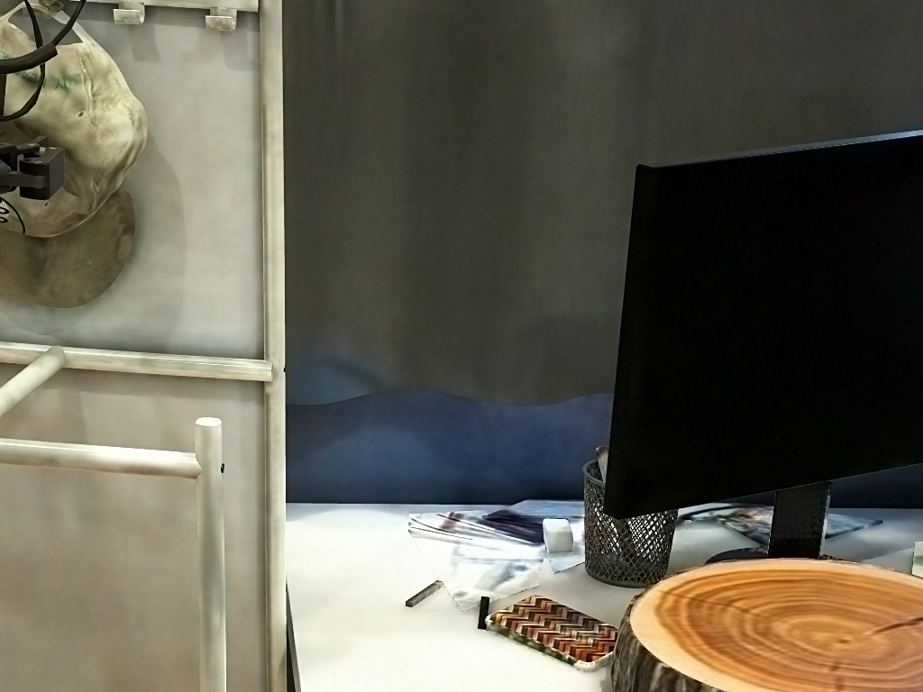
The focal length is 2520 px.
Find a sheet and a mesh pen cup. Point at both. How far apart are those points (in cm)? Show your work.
Sheet: at (474, 541), depth ≈ 246.3 cm
Mesh pen cup: at (614, 570), depth ≈ 236.6 cm
Gap in the image plane ≈ 13.2 cm
Depth gap = 246.3 - 236.6 = 9.7 cm
Distance = √(gap in the image plane² + depth gap²) = √(13.2² + 9.7²) = 16.4 cm
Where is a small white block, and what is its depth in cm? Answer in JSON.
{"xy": [554, 537], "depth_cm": 243.1}
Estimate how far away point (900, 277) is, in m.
2.359
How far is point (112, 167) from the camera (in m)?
1.972
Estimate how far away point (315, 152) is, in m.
2.337
